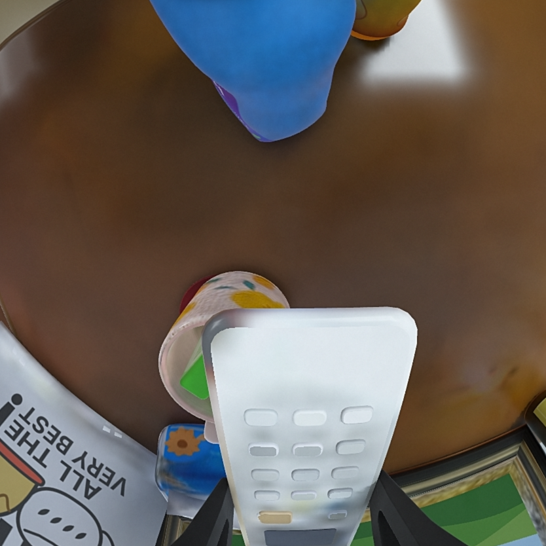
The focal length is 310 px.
<question>Say whether pixel (x=397, y=169) is located less than 10 centimetres from the camera that shot this. Return a boolean.</question>
<answer>False</answer>
<question>does the camera sit more than 54 centimetres from pixel (x=292, y=293)
Return a boolean.</question>
<answer>False</answer>
<question>If you measured from the camera, would the brown pump bottle near (x=543, y=416) or pixel (x=33, y=54) be closer?</question>
<answer>Pixel (x=33, y=54)</answer>
